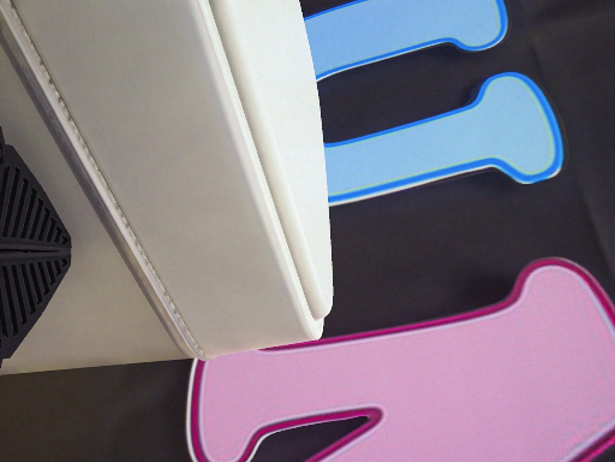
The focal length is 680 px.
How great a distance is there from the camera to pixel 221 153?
18.1 centimetres

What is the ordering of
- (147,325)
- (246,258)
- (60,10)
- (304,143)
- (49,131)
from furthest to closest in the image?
(304,143), (147,325), (246,258), (49,131), (60,10)

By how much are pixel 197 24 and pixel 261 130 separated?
0.040 metres

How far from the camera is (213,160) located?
18.3cm

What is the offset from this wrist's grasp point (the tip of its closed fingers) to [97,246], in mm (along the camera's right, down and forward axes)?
(21, -2, 3)

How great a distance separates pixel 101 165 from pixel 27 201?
21 mm

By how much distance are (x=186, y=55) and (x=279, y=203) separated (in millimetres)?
60

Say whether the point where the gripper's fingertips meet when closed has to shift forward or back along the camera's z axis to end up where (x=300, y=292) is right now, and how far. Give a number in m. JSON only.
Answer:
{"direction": "forward", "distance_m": 0.025}

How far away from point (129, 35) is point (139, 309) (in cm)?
10.1

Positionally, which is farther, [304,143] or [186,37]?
[304,143]

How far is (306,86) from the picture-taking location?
0.313 metres

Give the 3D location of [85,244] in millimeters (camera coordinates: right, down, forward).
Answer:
(-67, 4, 206)

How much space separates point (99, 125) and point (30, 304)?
0.051 m

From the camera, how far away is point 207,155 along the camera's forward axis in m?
0.182

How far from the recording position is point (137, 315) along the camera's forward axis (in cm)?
23.0

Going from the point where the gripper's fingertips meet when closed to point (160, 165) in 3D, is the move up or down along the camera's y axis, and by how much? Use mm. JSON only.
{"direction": "up", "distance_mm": 24}

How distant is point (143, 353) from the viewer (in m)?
0.248

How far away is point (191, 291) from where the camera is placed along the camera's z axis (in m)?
0.221

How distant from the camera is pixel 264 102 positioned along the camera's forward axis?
0.186 m

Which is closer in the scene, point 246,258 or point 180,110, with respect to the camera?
point 180,110

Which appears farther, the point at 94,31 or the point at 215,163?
the point at 215,163

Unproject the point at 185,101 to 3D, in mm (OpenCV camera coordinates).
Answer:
(-31, -32, 170)

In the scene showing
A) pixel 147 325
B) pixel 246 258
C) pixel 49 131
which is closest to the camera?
pixel 49 131

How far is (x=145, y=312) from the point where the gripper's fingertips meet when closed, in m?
0.045

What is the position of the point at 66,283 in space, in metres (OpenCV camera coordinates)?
(-0.078, 0.017, 0.219)

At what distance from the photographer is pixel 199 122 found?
6.86 inches

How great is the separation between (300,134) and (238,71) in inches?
3.19
